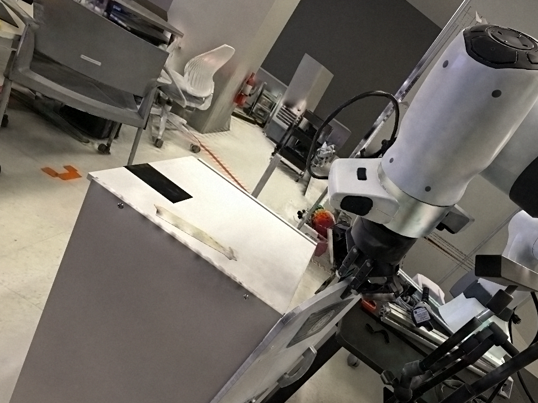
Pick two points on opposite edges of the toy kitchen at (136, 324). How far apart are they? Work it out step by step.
Physical size ≈ 30.8 cm
Endpoints: (49, 294), (244, 362)
Apparent size = √((244 - 49)² + (362 - 294)²) = 207 px
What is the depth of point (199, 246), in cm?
40.3
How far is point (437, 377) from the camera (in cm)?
59.8
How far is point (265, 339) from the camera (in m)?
0.404
